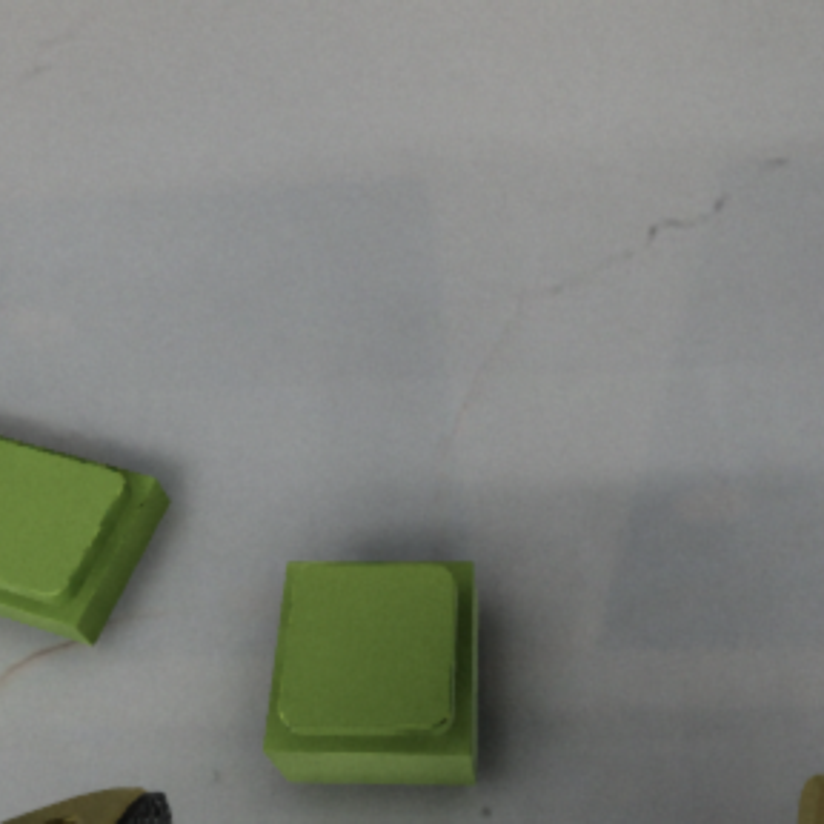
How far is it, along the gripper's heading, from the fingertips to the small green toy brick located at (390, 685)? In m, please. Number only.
0.05
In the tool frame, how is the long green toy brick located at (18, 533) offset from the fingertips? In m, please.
0.08 to the left; 0.02 down; 0.09 forward
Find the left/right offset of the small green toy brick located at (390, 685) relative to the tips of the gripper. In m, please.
0.01 to the left
